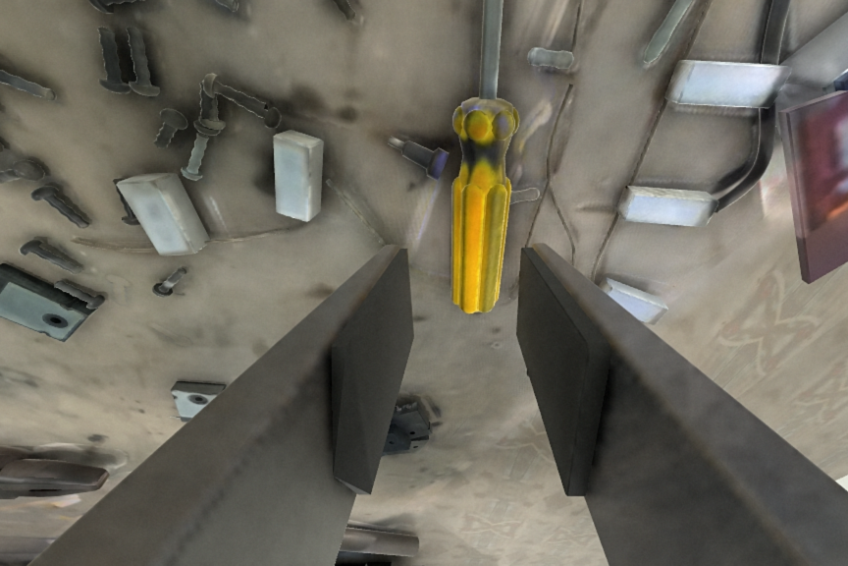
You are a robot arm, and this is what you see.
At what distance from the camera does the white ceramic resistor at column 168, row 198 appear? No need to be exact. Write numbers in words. Nine centimetres
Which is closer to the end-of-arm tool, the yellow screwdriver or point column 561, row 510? The yellow screwdriver
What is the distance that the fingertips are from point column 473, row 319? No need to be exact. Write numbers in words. Five centimetres
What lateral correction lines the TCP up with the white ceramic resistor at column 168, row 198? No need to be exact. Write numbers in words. Left by eight centimetres
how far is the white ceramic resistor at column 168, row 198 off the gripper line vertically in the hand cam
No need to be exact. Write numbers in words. Up by three centimetres
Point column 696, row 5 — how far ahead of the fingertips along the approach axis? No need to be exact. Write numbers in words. Two centimetres
